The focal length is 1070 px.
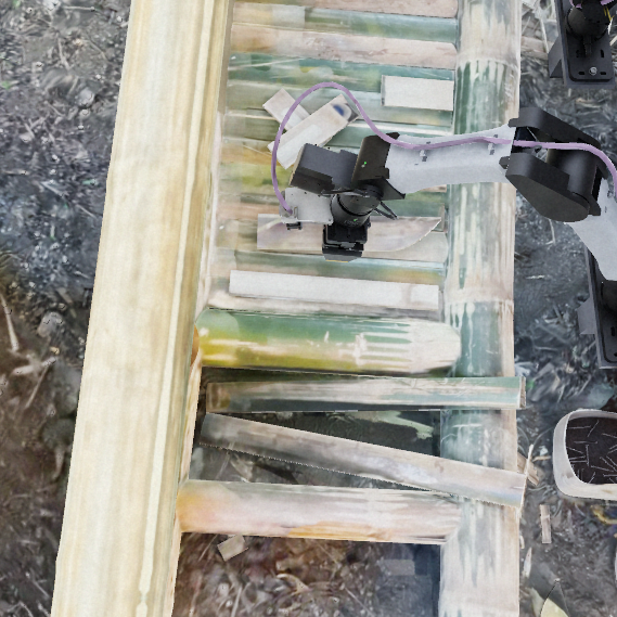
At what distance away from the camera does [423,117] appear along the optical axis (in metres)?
1.74

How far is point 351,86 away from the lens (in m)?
1.74

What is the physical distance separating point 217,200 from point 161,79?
54.5 centimetres

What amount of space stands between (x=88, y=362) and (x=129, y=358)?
0.05 m

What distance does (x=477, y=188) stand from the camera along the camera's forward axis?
1672 millimetres

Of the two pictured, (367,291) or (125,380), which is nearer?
(125,380)

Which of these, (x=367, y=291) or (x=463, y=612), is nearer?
(x=463, y=612)

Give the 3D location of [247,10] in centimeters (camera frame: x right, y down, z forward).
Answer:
(-10.0, -49.0, 176.7)

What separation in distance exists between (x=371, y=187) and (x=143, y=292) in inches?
16.61

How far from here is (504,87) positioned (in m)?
1.73

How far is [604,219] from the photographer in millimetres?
1333

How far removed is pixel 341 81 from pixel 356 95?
0.03 m

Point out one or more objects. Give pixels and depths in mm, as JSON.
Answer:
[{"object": "long pale strip", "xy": [255, 285], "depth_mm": 1625}, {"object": "loose slat", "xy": [274, 400], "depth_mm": 1635}]

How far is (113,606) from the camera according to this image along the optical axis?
3.257ft

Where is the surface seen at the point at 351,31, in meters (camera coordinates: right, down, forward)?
(0.072, -0.456, 1.773)

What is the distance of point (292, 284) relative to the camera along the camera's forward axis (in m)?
1.63

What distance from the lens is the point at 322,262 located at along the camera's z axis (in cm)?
165.8

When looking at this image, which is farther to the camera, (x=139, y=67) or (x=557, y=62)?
(x=557, y=62)
